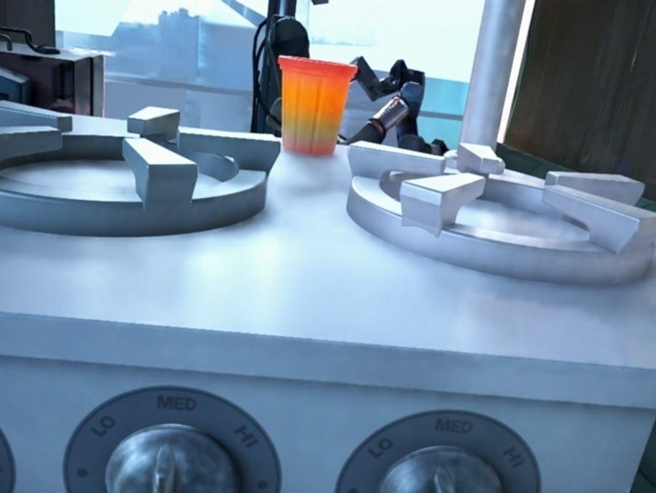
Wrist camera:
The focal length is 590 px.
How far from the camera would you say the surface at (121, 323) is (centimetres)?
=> 14.5 centimetres
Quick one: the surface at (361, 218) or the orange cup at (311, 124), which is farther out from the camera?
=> the orange cup at (311, 124)
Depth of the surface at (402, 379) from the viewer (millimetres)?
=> 154 millimetres
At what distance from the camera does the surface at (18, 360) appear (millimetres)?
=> 151 millimetres
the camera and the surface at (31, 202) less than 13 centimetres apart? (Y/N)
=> N
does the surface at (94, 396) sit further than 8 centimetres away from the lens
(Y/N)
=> Y
